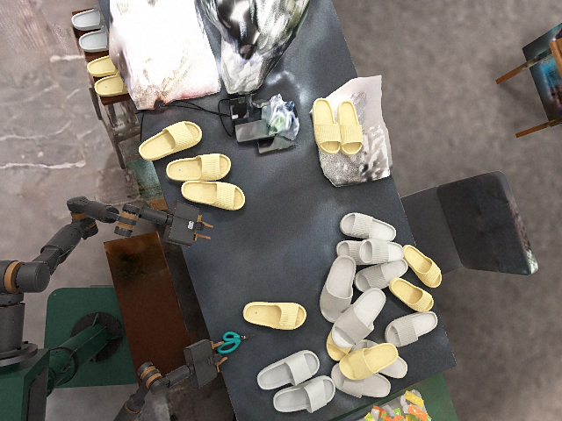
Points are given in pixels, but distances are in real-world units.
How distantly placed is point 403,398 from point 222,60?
1665 millimetres

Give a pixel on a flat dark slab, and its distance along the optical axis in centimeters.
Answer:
(287, 142), 144.5 centimeters

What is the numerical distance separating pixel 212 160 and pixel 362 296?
0.816 meters

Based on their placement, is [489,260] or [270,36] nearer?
[270,36]

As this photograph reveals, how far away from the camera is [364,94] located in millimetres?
1508

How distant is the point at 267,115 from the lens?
143.1 cm

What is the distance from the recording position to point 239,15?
1.366 m

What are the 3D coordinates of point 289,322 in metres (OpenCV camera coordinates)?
(0.033, 0.442, 1.329)

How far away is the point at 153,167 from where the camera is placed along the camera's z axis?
2057mm

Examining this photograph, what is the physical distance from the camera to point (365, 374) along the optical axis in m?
1.322

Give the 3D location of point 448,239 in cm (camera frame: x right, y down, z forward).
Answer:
(93.9, 16.0, 189.0)

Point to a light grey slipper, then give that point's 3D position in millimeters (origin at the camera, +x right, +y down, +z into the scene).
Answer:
(293, 396), at (51, 742, 1347)

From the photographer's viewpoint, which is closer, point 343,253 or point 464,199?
point 343,253

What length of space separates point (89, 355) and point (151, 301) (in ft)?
1.081

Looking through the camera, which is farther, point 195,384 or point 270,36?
point 270,36

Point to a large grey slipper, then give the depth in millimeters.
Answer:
[363,320], 1373 millimeters

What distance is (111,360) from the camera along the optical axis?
1752 mm

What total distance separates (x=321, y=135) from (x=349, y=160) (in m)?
0.176

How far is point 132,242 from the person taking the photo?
1.644 metres

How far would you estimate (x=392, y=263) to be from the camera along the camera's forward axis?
4.800ft
